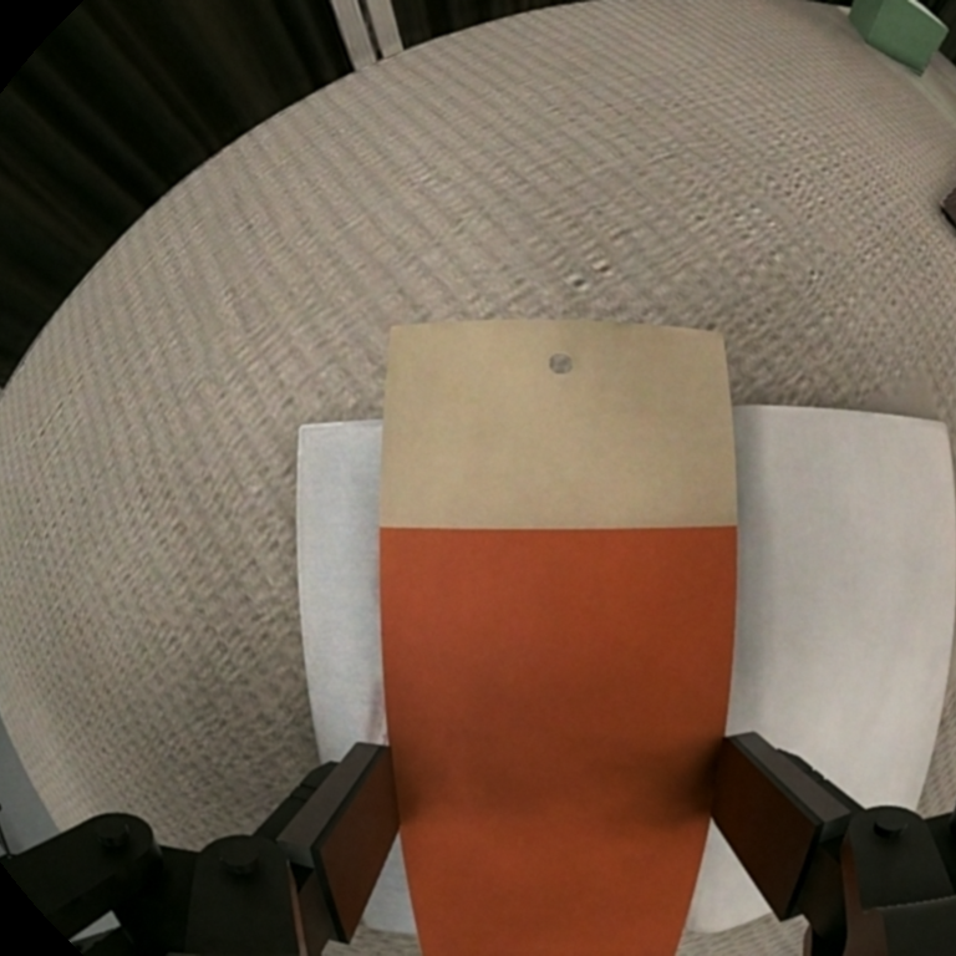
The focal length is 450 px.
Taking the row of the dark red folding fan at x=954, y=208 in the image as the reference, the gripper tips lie below it.
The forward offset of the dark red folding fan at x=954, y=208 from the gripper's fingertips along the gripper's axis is 5.1 cm.
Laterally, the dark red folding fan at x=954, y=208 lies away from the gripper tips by 25.9 cm right.
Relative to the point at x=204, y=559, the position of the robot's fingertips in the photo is lower.
